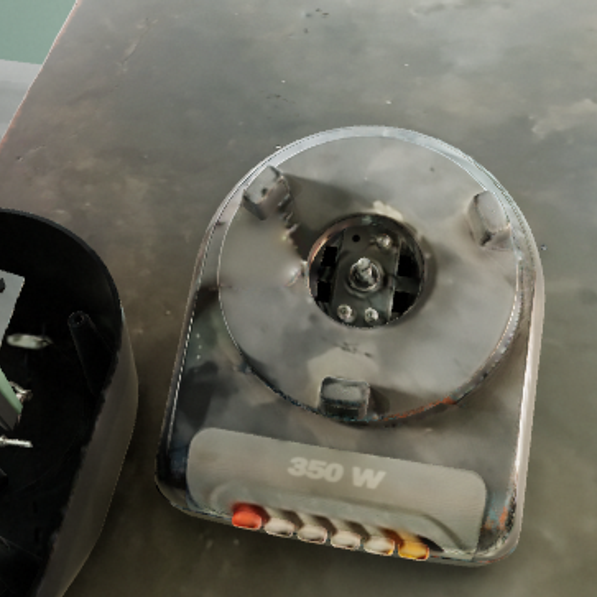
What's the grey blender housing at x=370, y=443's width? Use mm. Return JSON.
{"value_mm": 133}
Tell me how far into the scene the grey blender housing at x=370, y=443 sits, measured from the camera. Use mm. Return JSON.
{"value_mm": 267}
